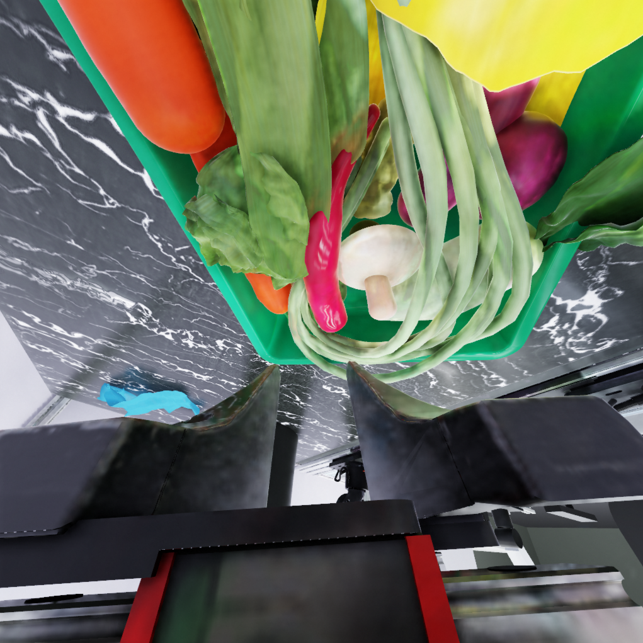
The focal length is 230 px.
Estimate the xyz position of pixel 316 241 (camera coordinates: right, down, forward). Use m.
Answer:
(-0.003, -0.048, 0.138)

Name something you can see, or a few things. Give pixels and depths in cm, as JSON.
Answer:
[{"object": "crumpled blue sheet", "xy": [153, 398], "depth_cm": 50.7}, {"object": "green leafy vegetable", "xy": [295, 75], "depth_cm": 9.5}, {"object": "red chili pepper", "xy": [317, 282], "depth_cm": 16.3}]

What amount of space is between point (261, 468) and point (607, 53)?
0.563 ft

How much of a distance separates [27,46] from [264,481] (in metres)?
0.30

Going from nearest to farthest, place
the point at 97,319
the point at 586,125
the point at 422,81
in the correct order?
the point at 422,81 → the point at 586,125 → the point at 97,319

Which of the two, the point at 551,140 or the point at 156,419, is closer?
the point at 551,140

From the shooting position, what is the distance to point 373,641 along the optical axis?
21 mm

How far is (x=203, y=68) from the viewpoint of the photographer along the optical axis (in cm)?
10.2

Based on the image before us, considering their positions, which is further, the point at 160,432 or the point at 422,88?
the point at 422,88

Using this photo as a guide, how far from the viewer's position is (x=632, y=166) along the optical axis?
0.10 m

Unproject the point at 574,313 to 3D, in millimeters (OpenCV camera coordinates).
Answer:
(266, -9, 245)

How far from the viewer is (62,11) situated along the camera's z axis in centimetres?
9.6

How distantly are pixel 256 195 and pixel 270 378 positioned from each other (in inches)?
3.91

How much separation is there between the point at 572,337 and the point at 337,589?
0.38m

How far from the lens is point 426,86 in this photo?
81 mm

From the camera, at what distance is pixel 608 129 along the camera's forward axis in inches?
4.09

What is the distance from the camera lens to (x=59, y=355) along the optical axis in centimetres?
45.0

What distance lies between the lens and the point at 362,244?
155 mm
